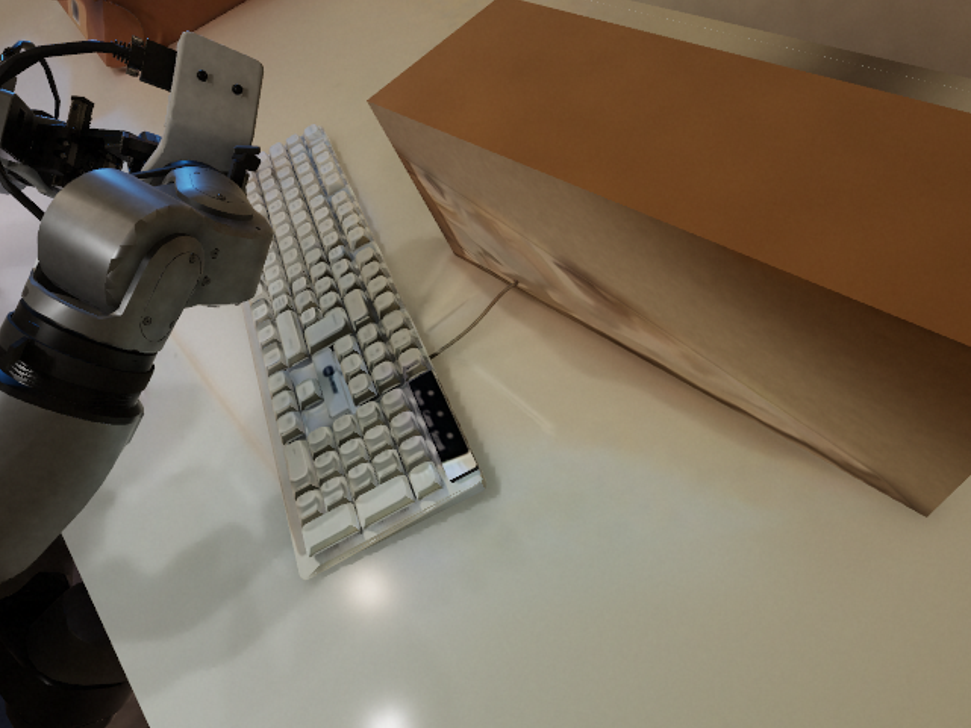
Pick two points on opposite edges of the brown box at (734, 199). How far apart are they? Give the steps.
Physical size ≈ 17.3 cm
Edge pixels: (645, 361), (806, 72)
Apparent size = √((806 − 645)² + (361 − 72)²) = 331 px
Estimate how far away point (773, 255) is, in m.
0.24
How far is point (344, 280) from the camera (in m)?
0.48
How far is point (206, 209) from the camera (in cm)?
30.3
